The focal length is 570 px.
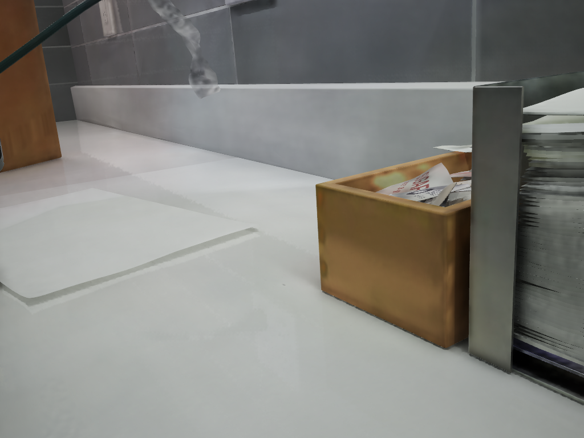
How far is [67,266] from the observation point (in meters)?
0.384

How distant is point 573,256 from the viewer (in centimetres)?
19.7

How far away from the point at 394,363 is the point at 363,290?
0.175 ft

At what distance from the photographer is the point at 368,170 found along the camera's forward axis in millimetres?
551

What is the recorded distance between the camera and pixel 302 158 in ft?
2.121

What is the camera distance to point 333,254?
301 mm

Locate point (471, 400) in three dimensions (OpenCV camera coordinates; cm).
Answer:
(6.7, 6.7, 21.1)

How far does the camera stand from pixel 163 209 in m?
0.520

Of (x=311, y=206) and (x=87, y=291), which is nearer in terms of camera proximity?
(x=87, y=291)

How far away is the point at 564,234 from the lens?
198mm

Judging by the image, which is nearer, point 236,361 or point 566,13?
point 236,361

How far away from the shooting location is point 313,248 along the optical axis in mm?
390

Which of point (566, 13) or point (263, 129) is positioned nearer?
point (566, 13)

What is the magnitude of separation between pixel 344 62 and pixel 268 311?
0.350m

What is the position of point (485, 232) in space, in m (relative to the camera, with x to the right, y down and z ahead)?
(0.075, 0.005, 0.221)

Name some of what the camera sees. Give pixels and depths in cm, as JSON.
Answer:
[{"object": "white sheet", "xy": [99, 227], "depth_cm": 47.4}]

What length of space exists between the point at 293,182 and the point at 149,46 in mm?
580

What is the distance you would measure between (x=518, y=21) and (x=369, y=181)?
186 mm
